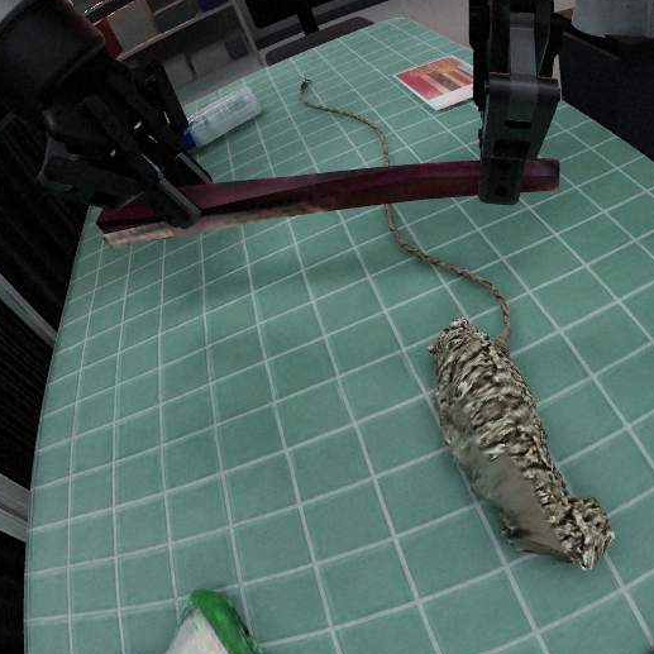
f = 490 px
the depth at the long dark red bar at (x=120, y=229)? Around 334 mm.
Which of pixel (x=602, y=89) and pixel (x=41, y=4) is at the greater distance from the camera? Pixel (x=602, y=89).
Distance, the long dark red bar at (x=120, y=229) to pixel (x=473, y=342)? Around 259 mm.
